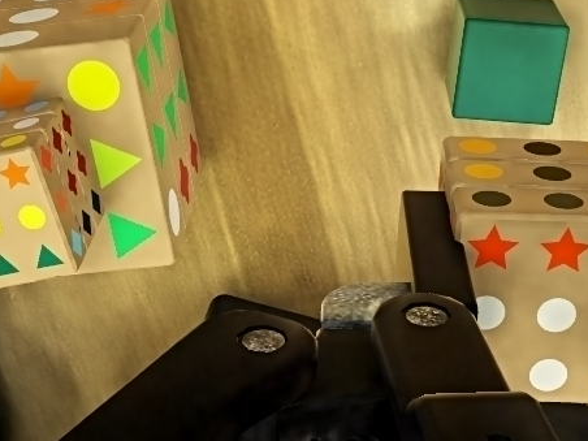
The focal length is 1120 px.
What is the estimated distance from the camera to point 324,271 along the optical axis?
32.8 centimetres

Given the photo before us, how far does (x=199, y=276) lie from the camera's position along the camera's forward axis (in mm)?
331

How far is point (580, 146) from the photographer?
0.173 m

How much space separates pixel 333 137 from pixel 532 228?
162 millimetres

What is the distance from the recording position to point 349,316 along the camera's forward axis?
13.8 centimetres

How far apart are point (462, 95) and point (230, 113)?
6.7 cm

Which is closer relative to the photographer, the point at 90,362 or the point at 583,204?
the point at 583,204

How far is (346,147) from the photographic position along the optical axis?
0.310 meters

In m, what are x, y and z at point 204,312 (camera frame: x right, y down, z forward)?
(-0.027, 0.028, 0.336)

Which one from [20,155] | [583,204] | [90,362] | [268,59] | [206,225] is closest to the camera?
[583,204]

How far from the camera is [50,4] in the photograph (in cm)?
27.7

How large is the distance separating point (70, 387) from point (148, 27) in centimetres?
13.5

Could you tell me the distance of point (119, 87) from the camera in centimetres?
24.6

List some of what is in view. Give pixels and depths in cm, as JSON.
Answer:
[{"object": "wooden cube", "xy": [46, 40], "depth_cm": 24.8}]

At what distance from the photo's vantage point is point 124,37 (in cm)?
24.3

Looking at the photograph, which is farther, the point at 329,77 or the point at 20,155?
the point at 329,77

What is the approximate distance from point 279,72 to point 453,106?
2.02 inches

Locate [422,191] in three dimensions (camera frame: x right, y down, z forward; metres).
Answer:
(0.019, -0.004, 0.167)
